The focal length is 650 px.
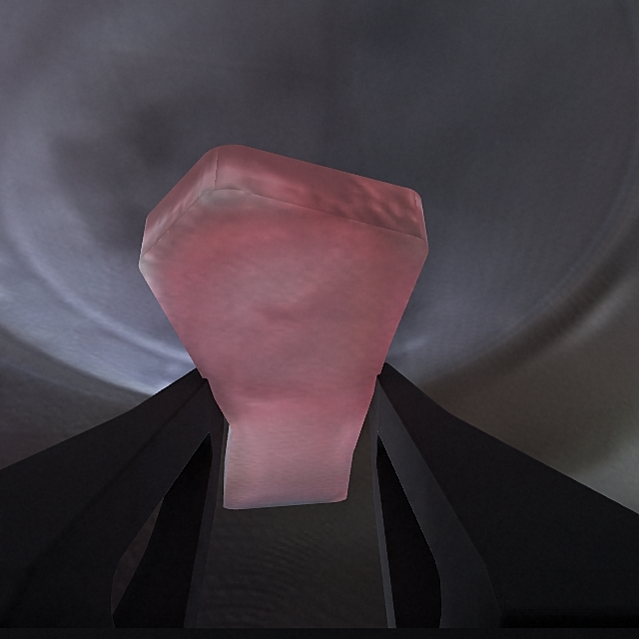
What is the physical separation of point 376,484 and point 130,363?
0.10 metres

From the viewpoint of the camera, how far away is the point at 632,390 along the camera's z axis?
0.18 m

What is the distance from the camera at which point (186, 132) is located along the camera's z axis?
0.13 meters

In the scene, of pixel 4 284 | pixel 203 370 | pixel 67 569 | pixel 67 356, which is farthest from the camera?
pixel 67 356

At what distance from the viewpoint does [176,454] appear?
0.09m

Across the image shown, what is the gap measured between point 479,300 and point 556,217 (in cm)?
3.2

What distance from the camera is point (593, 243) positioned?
16.5 cm

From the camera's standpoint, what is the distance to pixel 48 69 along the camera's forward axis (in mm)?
120

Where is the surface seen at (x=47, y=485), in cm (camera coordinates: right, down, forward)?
(-2.7, 1.7, 6.5)

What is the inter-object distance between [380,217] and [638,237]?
0.11 m

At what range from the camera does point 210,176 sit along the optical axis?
0.234 ft

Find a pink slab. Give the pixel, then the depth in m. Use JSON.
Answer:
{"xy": [299, 349], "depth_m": 0.103}

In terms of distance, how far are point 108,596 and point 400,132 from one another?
0.341 ft

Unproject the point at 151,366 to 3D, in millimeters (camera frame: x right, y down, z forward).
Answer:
(-51, 14, 196)

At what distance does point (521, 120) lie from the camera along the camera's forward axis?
136 mm

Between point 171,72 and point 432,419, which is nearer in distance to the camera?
point 432,419

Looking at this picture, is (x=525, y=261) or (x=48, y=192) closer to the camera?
(x=48, y=192)

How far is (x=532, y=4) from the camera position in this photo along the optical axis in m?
0.12
